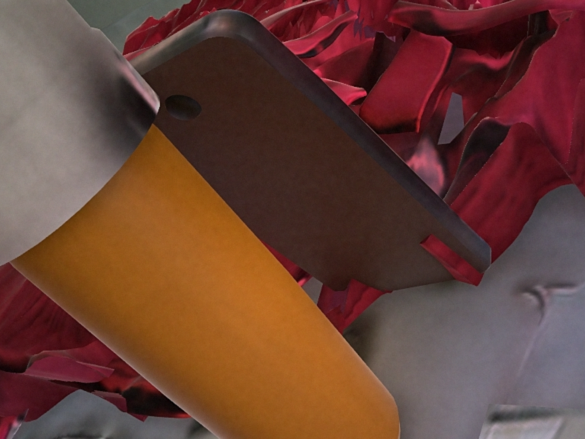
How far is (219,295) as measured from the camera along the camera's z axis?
0.667 ft

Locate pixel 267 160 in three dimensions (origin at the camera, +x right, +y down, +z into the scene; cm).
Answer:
(-0.9, -2.1, 24.8)

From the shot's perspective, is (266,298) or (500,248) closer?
(266,298)

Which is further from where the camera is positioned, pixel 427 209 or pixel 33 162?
pixel 427 209

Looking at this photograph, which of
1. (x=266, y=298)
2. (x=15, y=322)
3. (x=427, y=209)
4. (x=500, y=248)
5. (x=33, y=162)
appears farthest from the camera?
(x=15, y=322)

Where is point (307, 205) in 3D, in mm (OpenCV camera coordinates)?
(6, -5, 270)

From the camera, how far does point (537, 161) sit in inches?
11.52

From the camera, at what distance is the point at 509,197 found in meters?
0.287

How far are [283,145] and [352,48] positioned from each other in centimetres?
17.7

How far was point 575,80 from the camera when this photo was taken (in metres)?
0.262

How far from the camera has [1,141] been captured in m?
0.161

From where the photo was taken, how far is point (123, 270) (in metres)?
0.189

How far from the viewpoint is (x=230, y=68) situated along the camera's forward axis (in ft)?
0.682

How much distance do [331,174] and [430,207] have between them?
39 millimetres

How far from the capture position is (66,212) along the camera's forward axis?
0.563ft

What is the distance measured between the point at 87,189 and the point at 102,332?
5.2cm

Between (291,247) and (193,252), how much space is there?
108 millimetres

